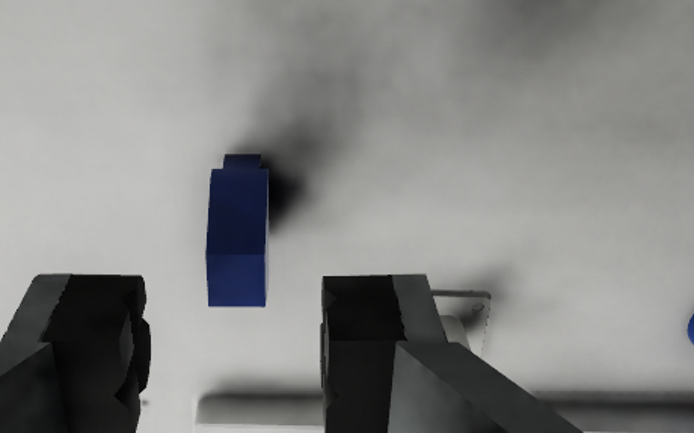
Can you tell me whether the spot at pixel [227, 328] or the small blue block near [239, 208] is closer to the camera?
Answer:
the small blue block near [239, 208]
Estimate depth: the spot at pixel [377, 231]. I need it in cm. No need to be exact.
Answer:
14 cm
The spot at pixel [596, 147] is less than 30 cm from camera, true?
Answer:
yes
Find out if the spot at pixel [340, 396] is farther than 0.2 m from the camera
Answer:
no
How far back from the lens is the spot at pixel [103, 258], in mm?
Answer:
143 mm
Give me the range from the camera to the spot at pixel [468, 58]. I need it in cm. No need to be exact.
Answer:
13 cm
